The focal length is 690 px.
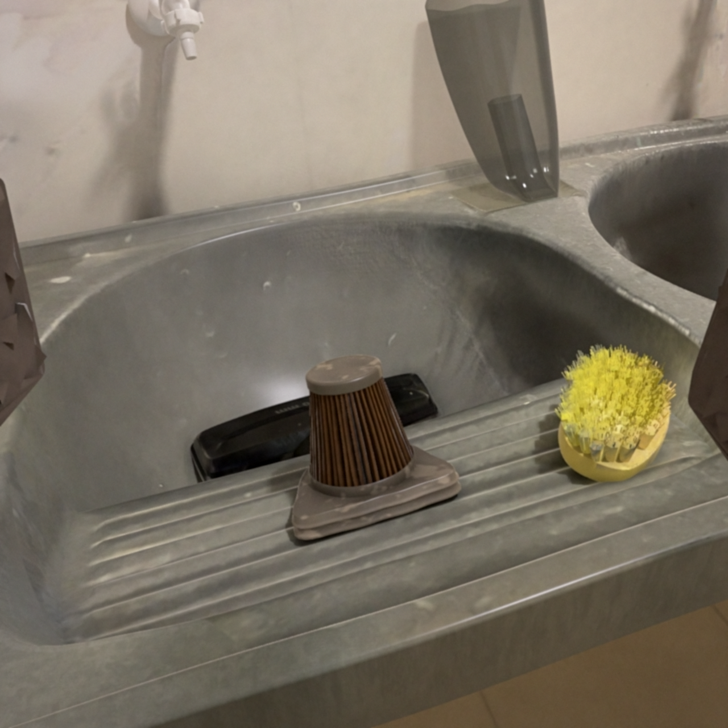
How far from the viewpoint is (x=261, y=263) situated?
737 mm

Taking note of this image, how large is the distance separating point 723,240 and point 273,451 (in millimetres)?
622

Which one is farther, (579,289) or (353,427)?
(579,289)

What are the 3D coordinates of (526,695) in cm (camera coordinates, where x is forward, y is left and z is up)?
(110.1, -25.9, -52.8)

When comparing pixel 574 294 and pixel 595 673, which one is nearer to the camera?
pixel 574 294

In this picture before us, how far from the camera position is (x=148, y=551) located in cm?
43.6

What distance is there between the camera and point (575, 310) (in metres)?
0.605

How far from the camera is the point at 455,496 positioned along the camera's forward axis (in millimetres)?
441

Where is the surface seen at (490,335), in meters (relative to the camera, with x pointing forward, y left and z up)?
(0.703, -0.129, 0.029)

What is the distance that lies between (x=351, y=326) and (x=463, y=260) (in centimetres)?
14.4

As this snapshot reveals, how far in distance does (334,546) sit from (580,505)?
143 millimetres

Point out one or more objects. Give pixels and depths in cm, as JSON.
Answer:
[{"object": "pleated vacuum filter", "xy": [349, 467], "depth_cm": 42.2}, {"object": "white wall tap", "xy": [169, 12], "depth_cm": 57.1}, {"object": "yellow scrubbing brush", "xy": [596, 410], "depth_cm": 43.2}]

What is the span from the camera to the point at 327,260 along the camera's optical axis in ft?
2.471

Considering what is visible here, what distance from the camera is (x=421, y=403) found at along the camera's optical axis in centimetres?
68.4

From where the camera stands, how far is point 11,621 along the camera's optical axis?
0.354 m

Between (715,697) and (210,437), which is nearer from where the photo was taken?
(210,437)

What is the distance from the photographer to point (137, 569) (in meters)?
0.428

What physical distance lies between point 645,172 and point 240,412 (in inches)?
21.41
